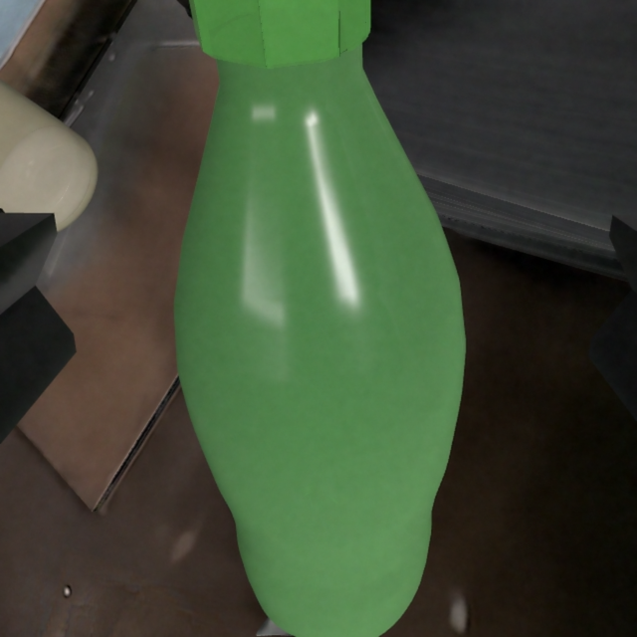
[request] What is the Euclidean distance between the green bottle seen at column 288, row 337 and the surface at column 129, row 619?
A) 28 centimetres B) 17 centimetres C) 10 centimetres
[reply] A
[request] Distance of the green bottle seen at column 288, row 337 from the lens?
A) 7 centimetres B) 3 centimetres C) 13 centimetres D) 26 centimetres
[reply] C
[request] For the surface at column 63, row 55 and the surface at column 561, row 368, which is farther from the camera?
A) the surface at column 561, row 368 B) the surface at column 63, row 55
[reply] B
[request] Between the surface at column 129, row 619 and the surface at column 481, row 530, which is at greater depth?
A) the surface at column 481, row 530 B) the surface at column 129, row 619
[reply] B
